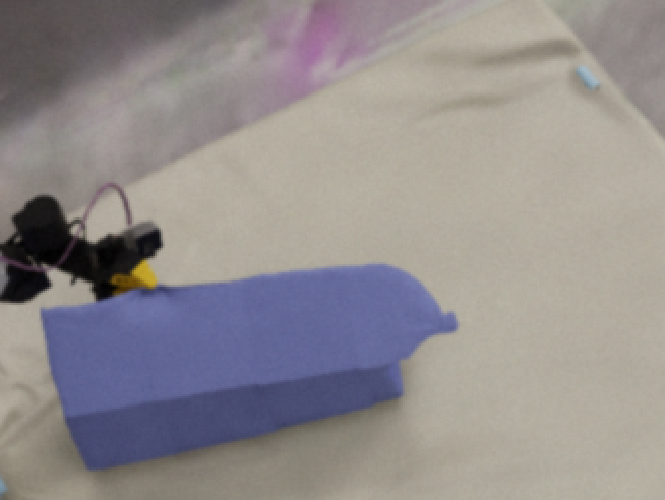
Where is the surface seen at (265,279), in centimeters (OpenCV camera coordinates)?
(-9.7, 4.3, 448.6)

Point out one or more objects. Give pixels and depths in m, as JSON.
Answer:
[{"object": "blue shirt", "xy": [253, 379], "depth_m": 4.495}]

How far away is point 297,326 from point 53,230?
38.4cm

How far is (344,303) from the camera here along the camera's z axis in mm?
4471

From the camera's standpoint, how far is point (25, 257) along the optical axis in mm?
4585

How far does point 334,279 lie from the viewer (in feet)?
14.671

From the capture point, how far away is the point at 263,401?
4.541 m

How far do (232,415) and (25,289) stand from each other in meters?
0.358

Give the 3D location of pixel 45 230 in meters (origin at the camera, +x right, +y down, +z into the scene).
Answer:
(-0.418, -0.028, 4.514)

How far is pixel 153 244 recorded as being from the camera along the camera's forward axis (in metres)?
4.586

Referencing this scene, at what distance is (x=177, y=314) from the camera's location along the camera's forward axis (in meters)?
4.494

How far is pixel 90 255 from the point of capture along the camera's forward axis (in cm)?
450.6

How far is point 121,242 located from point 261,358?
0.271 meters

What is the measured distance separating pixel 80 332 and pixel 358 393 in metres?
0.422

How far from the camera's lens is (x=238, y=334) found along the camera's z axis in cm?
449.2
